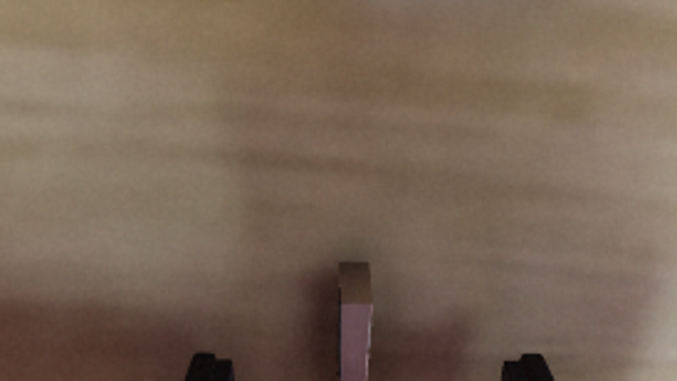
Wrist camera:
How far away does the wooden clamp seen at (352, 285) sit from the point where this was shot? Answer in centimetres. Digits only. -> 12.9
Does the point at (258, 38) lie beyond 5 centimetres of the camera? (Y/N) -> Y
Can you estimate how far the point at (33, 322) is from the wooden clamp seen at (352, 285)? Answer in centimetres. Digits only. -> 6.7
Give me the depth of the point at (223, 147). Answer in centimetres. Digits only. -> 12.4
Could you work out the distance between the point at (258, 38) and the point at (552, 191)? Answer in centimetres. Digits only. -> 5.9
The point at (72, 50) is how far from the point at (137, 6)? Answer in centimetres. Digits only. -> 1.3
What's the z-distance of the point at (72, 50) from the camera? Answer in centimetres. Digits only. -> 11.6
